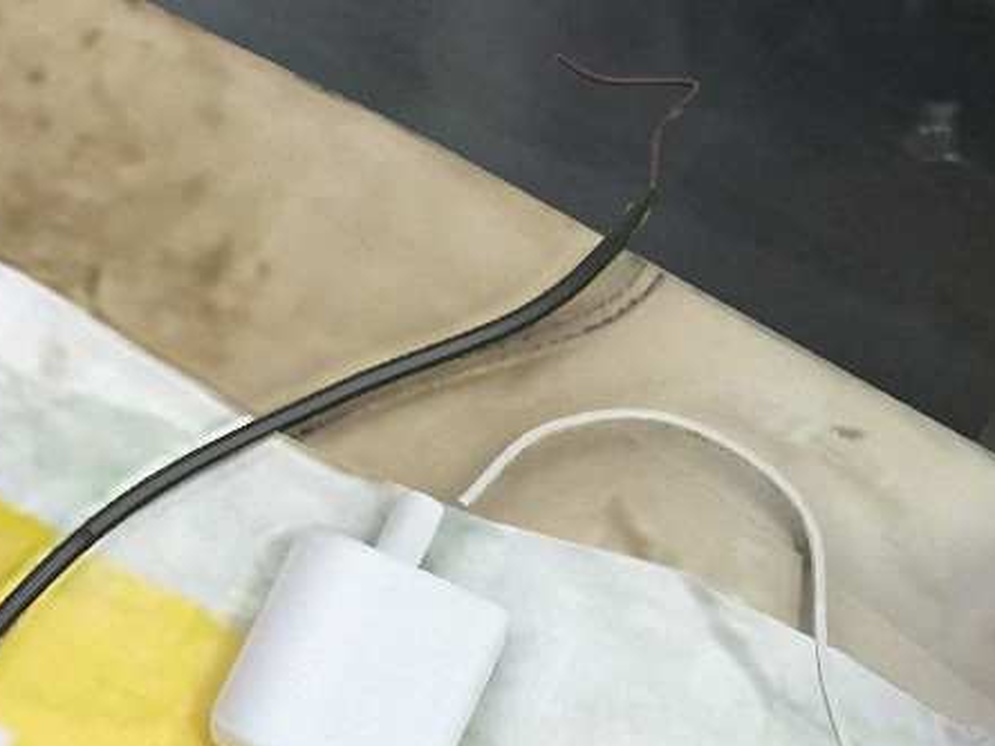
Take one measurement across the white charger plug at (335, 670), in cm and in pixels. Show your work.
True size ≈ 4.7 cm
Opposite edges: (251, 629), (461, 733)
Size in pixels = √((461 − 251)² + (733 − 629)²) = 234 px
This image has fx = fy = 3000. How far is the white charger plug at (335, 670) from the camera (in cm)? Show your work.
Distance from the camera = focal length × true size / size in pixels = 3000 × 4.7 / 234 = 60.3 cm
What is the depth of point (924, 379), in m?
1.023
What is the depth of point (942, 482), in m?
0.671
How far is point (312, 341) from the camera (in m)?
0.660
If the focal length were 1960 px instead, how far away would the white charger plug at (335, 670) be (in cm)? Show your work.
Distance from the camera = focal length × true size / size in pixels = 1960 × 4.7 / 234 = 39.4 cm
